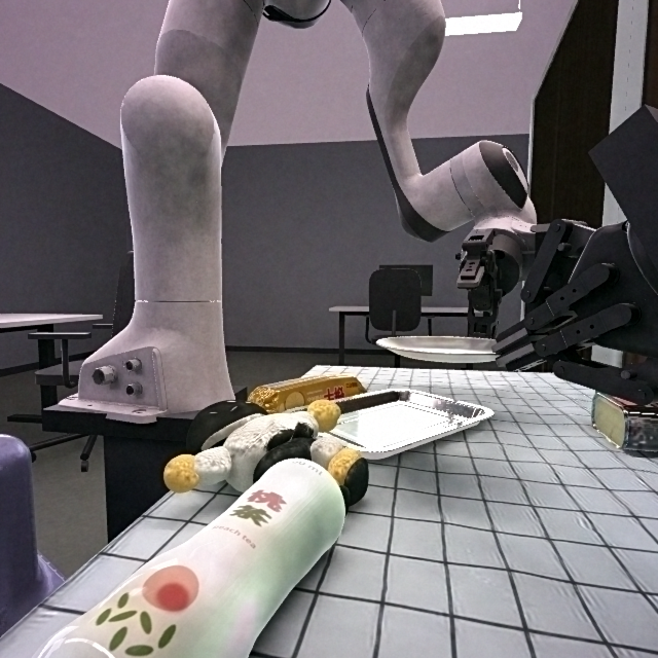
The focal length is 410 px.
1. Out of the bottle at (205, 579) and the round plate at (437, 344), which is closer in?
bottle
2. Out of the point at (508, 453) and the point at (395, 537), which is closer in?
point at (395, 537)
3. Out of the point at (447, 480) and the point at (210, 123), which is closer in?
point at (447, 480)
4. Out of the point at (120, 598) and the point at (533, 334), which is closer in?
point at (120, 598)
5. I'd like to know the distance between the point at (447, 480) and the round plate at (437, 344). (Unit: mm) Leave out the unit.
134
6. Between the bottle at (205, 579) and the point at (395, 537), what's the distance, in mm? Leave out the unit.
164
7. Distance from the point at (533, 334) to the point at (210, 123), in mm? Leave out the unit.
387
